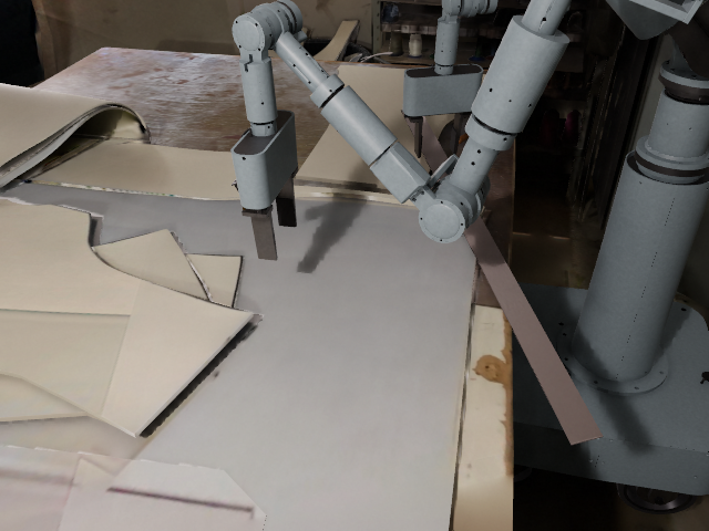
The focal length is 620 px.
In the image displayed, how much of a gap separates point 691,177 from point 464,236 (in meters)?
0.42

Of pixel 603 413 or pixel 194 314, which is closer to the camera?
pixel 194 314

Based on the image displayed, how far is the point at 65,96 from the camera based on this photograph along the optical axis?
1446 millimetres

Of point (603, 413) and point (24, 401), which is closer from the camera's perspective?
point (24, 401)

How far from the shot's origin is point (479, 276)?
109.1 cm

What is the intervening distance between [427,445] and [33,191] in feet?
3.39

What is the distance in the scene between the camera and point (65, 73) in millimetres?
1982

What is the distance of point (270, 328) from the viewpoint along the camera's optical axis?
971 millimetres

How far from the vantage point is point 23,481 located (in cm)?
75.4

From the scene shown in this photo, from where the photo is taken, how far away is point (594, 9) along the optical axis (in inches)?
85.92

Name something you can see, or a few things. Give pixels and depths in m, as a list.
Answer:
- long flat strip (504, 293): 1.037 m

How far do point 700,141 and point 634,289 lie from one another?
31.8 cm

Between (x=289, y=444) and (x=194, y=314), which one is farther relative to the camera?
(x=194, y=314)

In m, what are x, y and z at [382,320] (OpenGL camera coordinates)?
(0.044, -0.086, -0.979)

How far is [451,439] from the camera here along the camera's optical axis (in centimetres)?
79.4

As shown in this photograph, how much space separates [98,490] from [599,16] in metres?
2.13

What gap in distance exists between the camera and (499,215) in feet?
4.11

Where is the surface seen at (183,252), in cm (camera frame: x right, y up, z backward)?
(-31.6, 2.3, -114.7)
